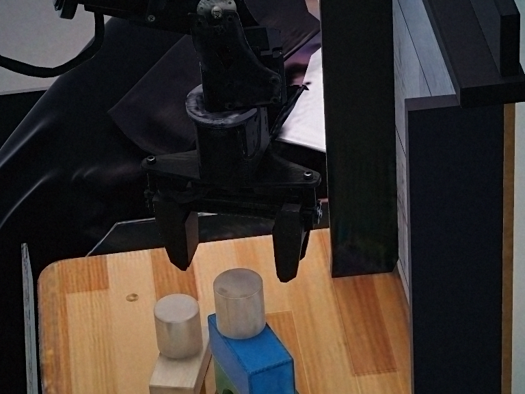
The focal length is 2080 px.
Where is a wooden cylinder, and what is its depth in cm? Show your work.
Location: (247, 312)
Opposite edges: (236, 268), (242, 339)
Span in pixels = √((242 − 236)² + (339 − 268)²) = 71 px
Physical span ≈ 4.1 cm
Depth = focal length × physical span ÷ span in pixels = 2080 × 4.1 ÷ 71 = 120.1 cm
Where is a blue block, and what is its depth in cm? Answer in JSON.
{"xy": [275, 372], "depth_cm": 117.3}
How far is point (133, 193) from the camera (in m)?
1.569
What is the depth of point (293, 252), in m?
1.149
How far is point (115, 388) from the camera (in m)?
1.341
